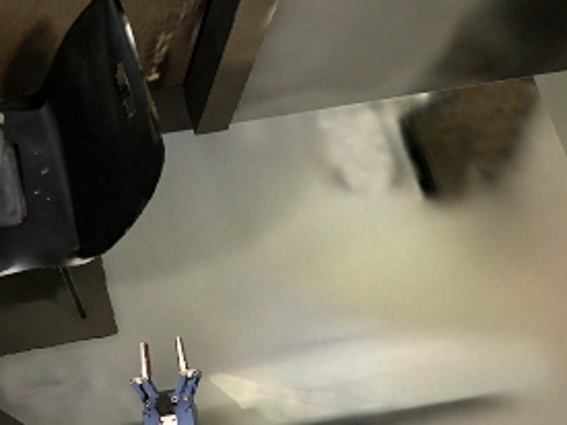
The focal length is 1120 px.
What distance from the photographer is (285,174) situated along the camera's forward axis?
300.4cm

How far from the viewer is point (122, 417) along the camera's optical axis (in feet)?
8.605

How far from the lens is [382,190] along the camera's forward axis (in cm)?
305.3

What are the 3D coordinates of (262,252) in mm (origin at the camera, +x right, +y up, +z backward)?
(-54, -104, -2892)

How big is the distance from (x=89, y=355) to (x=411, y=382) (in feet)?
2.652

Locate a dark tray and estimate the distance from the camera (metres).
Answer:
(7, 201), 2.287 metres

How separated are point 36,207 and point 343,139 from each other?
1052 millimetres

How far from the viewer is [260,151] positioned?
3015mm

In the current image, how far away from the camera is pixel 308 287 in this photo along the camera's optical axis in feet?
9.453

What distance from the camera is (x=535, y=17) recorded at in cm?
299.2

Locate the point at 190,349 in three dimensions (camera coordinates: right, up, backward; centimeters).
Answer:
(-22.7, -33.7, -273.5)

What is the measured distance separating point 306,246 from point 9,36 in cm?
94.2

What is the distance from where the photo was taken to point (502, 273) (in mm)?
3034

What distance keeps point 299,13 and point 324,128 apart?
53.6cm

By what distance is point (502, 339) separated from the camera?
295.2 cm

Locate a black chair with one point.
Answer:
(62, 141)
